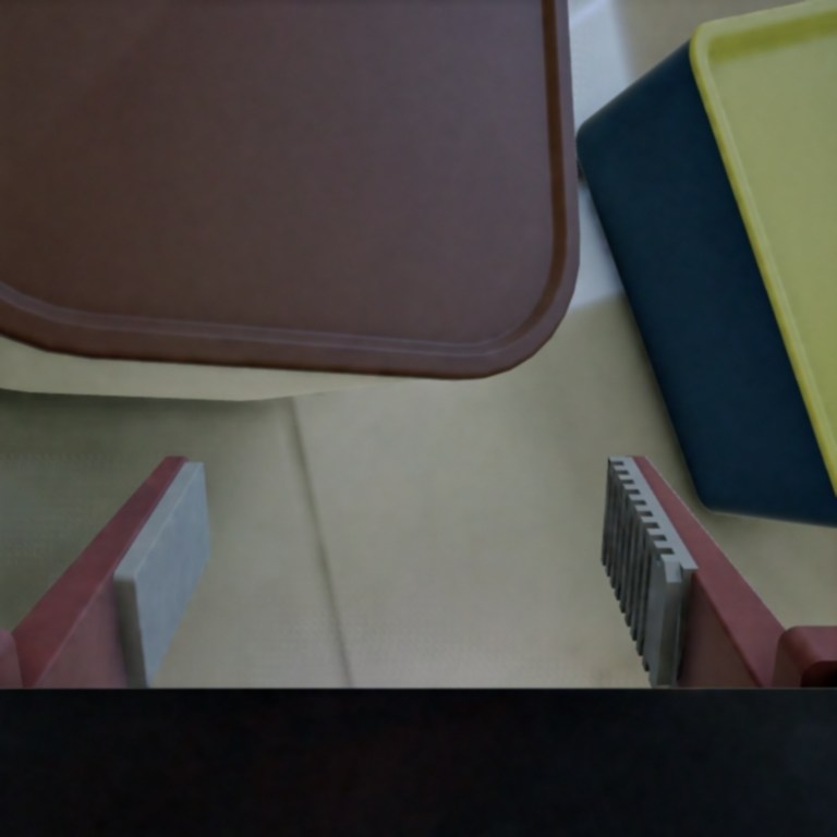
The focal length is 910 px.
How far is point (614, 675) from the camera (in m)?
0.435
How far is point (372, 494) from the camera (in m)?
0.378
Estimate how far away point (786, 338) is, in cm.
39.0
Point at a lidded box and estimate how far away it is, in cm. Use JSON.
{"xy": [686, 289], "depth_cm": 42.8}
